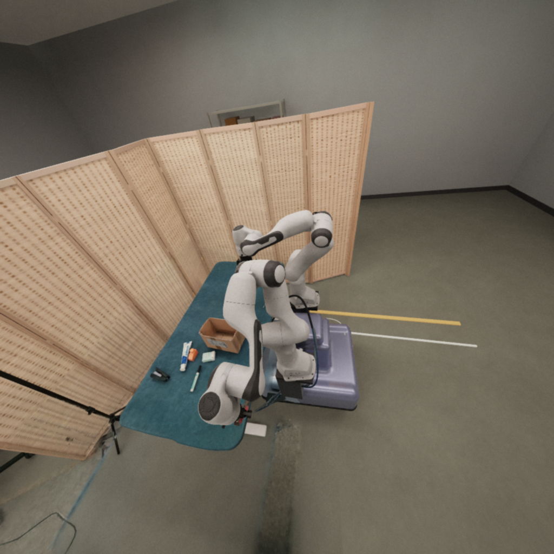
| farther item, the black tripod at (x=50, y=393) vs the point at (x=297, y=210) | The point at (x=297, y=210). |
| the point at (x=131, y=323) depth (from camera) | 5.9 feet. |
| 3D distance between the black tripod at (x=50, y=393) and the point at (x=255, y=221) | 6.4 feet. |
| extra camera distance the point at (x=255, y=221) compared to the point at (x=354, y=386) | 2.6 feet. |
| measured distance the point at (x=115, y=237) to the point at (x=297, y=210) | 5.1 feet. |
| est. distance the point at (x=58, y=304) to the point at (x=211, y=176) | 5.0 feet. |
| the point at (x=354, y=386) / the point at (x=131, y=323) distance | 6.2 feet. |
